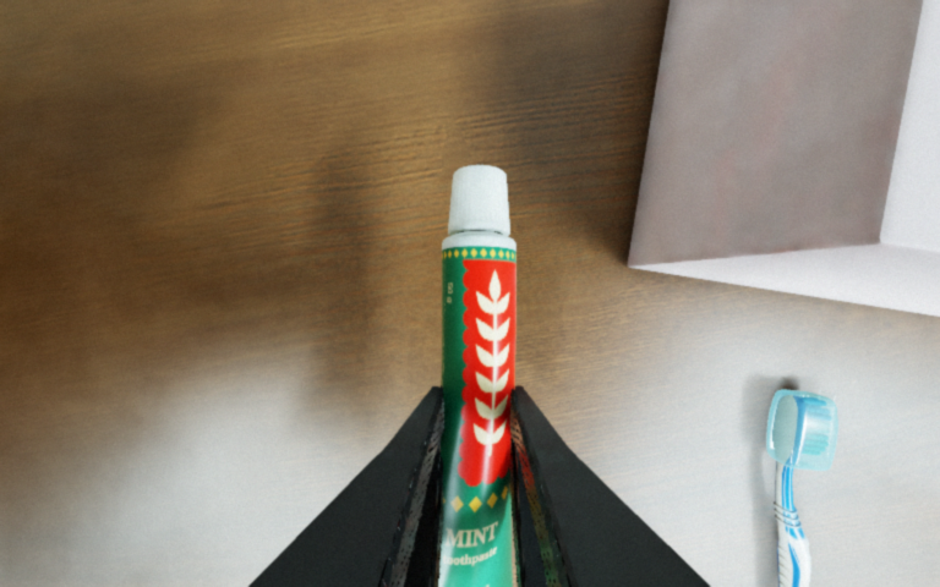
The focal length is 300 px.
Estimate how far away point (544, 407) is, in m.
0.155
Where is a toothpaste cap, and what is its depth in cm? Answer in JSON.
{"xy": [490, 196], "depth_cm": 7.9}
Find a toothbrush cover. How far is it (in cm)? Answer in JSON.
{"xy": [801, 437], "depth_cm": 14.0}
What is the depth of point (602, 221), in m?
0.153
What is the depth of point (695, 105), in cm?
11.8
